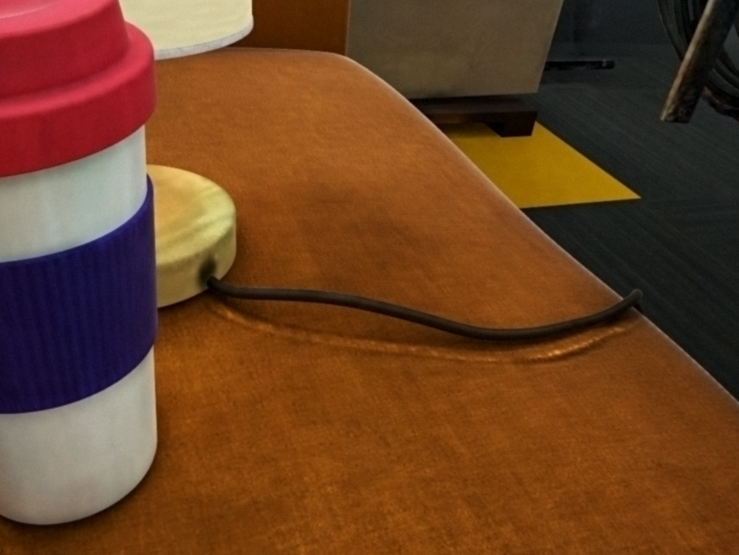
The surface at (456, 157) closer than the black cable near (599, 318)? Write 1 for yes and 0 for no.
0

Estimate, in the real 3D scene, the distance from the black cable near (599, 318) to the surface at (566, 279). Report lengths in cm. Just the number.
5

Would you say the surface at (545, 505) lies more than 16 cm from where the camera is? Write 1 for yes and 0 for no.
1

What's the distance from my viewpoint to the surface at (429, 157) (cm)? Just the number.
61

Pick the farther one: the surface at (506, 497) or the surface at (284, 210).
surface at (284, 210)

